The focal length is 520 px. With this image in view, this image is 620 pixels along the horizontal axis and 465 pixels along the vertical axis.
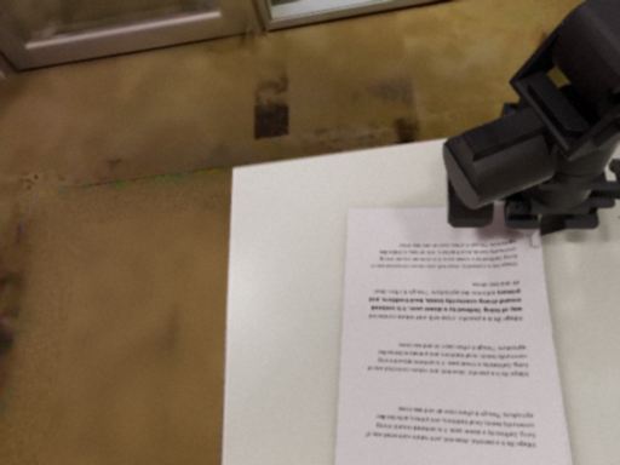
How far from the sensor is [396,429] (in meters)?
0.50

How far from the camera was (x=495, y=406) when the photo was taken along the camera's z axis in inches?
19.64

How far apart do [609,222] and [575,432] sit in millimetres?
231

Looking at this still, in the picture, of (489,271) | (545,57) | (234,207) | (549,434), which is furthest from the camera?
(234,207)

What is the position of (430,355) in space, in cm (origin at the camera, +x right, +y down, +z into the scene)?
(12.3, 12.6, 53.0)

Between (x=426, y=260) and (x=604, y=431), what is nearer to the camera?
(x=604, y=431)

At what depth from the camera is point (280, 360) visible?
560mm

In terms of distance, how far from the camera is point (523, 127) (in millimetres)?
355

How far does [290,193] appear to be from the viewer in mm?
654

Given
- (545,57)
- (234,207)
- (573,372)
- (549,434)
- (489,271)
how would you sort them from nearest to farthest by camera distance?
(545,57) → (549,434) → (573,372) → (489,271) → (234,207)

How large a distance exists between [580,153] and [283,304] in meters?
0.35

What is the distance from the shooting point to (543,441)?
472 mm

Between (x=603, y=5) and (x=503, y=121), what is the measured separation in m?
0.09

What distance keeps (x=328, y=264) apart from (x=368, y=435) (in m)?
0.19

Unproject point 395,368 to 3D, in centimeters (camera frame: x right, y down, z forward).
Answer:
(8.7, 14.0, 53.0)

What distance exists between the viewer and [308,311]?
1.901ft

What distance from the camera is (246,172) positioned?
0.68 metres

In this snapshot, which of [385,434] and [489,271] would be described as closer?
[385,434]

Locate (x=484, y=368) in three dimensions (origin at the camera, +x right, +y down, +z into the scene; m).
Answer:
(0.174, 0.136, 0.516)

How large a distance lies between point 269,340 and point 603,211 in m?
0.40

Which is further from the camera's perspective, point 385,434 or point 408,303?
point 408,303

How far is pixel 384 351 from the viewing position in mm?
540
